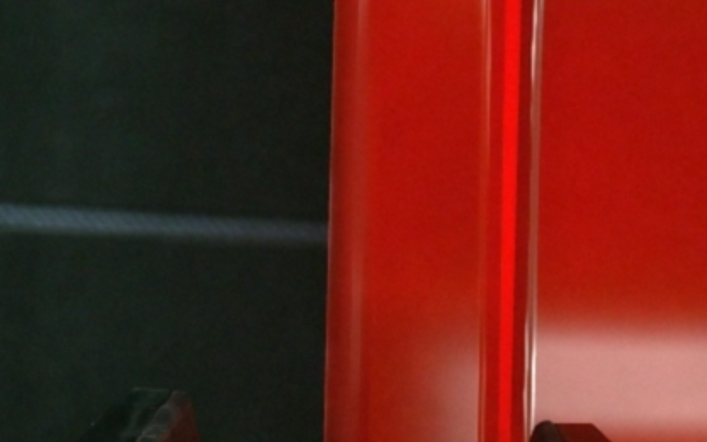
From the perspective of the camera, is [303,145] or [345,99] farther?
[303,145]

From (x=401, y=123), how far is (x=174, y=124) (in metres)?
0.09

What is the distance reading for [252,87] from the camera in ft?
0.66

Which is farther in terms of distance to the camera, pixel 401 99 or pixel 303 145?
pixel 303 145

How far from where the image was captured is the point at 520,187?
7.56 inches

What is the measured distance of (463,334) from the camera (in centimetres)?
11.9

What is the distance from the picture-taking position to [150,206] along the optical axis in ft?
0.66

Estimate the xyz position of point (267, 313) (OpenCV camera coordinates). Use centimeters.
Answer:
(-1.2, 1.2, 20.0)

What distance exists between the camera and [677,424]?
19.2 centimetres

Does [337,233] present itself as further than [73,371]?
No

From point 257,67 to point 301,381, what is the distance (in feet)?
0.14

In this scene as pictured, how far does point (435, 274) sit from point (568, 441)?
2.8cm

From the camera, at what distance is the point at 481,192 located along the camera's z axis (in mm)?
119

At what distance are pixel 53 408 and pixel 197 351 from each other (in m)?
0.02

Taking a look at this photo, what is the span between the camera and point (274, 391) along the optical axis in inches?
7.85

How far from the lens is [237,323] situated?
0.20 meters

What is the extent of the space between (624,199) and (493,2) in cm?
7.8

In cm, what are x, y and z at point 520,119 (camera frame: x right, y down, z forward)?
(2.2, -1.3, 19.2)

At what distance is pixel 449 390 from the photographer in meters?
0.12

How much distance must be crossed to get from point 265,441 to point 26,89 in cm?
5.8

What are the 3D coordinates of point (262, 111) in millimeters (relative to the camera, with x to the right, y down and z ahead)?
(-12, -15, 201)
